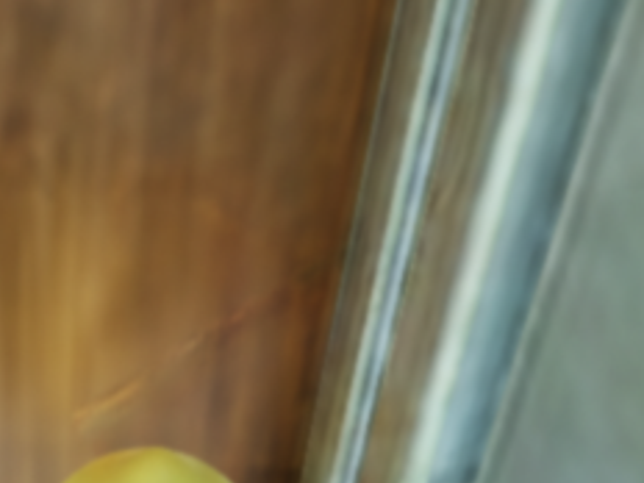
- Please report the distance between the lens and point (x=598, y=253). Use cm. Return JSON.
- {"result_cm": 13.0}
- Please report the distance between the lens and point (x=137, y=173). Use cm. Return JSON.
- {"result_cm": 15.3}
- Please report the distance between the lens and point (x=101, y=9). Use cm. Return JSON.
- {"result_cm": 14.1}
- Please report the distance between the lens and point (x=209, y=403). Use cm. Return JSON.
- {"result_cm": 17.7}
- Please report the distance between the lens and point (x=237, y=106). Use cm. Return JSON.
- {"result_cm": 15.6}
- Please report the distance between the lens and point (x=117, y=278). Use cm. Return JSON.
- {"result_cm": 15.9}
